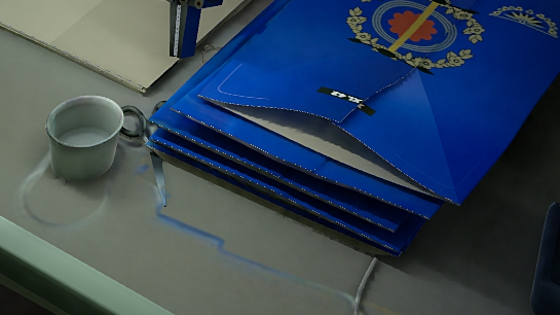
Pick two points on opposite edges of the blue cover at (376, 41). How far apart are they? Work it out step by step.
Actual size ≈ 28.7 cm
Edges: (288, 4), (534, 107)
Apparent size = √((534 − 288)² + (107 − 4)²) = 267 px
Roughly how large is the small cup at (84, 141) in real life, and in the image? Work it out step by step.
Actual size ≈ 8.8 cm
Edges: (84, 95), (84, 179)
Apparent size = 179 − 95 = 84 px
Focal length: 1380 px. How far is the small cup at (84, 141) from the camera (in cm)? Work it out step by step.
Depth = focal length × actual size / apparent size = 1380 × 8.8 / 84 = 144.6 cm
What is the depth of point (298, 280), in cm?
129.3
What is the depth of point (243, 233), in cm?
134.0
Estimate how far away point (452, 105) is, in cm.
136.1
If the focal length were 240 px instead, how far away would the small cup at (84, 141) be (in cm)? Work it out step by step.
Depth = focal length × actual size / apparent size = 240 × 8.8 / 84 = 25.1 cm
